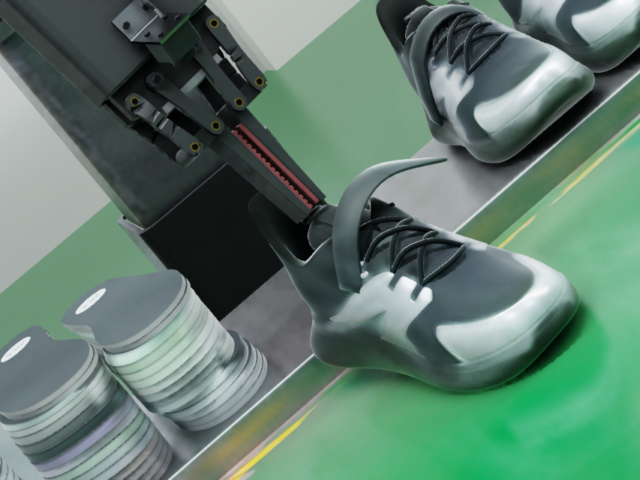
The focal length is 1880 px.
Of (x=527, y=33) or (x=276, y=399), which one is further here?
(x=527, y=33)

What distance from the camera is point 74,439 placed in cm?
125.3

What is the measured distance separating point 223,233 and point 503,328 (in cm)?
72.4

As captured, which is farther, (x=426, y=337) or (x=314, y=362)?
(x=314, y=362)

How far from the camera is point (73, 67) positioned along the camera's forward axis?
3.753 feet

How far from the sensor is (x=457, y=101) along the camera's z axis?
135.6 centimetres

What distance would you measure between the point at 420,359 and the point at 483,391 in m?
0.05

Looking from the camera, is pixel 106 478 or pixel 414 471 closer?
pixel 414 471

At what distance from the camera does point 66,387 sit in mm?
1250

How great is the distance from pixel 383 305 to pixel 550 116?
0.24 metres

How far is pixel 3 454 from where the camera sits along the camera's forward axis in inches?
104.36

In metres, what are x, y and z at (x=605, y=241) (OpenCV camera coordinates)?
(0.177, 0.001, 1.161)

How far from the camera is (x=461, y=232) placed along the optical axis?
4.234 ft

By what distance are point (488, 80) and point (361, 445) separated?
31.2cm

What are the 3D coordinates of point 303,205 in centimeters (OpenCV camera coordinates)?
(-1.0, -2.2, 117.1)

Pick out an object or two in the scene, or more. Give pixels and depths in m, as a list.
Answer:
- dark grey insole (33, 382): 1.308 m
- black grey sneaker (378, 282): 1.127 m

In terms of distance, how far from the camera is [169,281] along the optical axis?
130.9cm

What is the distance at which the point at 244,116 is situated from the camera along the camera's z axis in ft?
3.84
